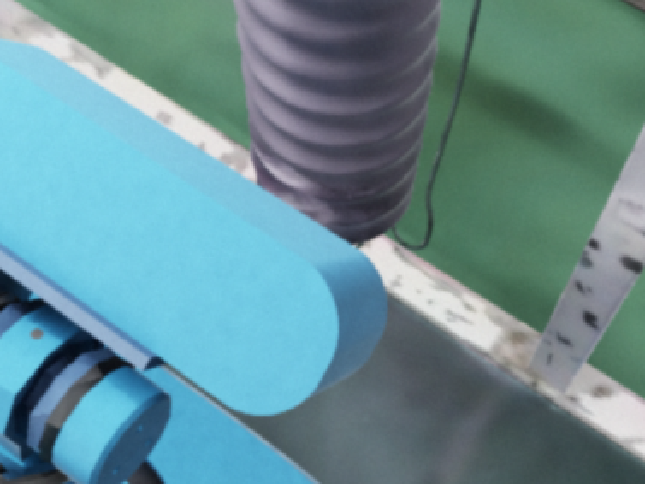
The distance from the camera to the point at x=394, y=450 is 32.6 inches.
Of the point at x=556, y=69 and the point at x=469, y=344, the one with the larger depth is the point at x=556, y=69.
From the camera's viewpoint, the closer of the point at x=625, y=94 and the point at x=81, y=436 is the point at x=81, y=436.
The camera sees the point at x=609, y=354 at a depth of 34.9 inches.
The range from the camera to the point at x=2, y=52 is 11.1 inches.
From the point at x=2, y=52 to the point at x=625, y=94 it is 32.9 inches.
